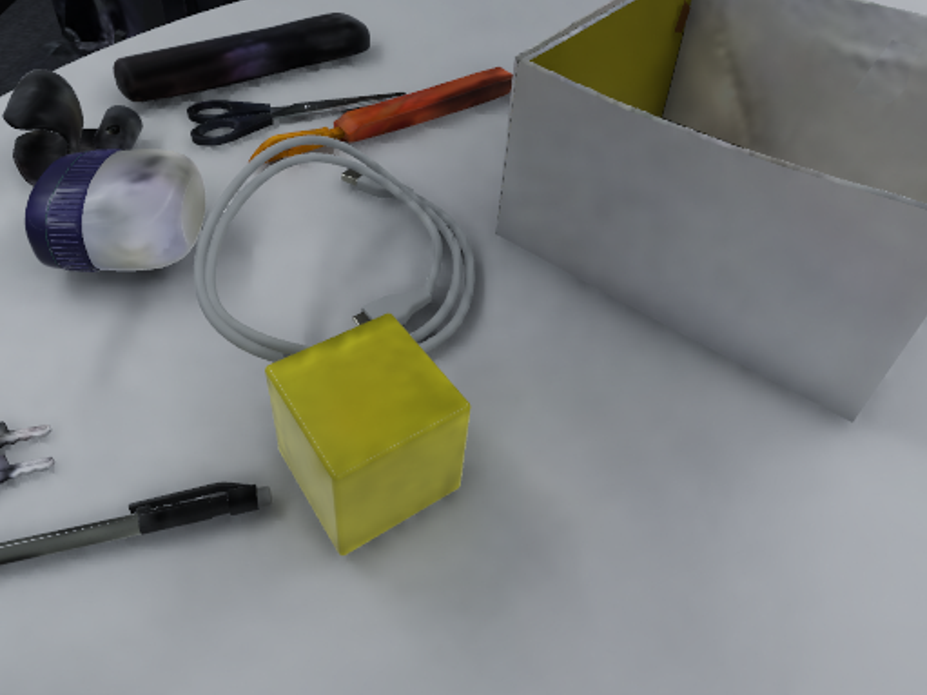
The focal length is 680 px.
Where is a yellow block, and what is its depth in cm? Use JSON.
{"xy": [381, 465], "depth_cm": 20.4}
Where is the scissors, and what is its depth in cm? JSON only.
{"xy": [256, 115], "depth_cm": 43.9}
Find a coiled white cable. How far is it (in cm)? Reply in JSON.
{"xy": [214, 313], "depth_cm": 25.0}
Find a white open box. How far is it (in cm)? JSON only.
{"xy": [793, 160], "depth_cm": 40.8}
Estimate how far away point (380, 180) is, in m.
0.353
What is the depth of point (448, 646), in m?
0.206
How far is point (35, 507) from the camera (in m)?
0.239
